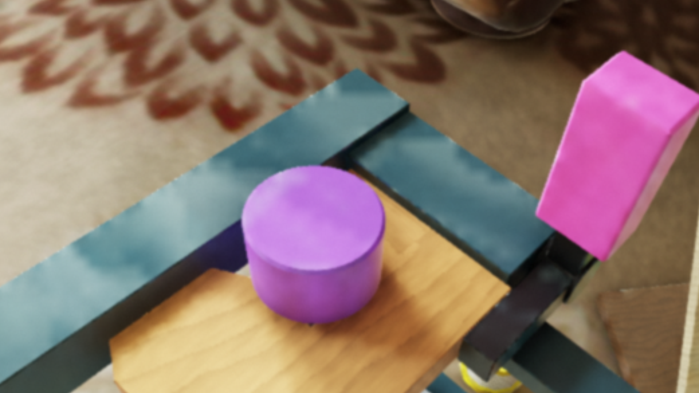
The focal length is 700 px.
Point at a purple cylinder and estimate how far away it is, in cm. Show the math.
Position in the image: (307, 228)
Endpoints: (304, 166), (331, 321)
Apparent size = sqrt((331 - 304)^2 + (321 - 166)^2) = 157 px
Real size ≈ 2.8 cm
Depth = focal length * real size / apparent size = 700 * 2.8 / 157 = 12.5 cm
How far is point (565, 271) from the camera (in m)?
0.137
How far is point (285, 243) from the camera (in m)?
0.114
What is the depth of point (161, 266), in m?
0.123
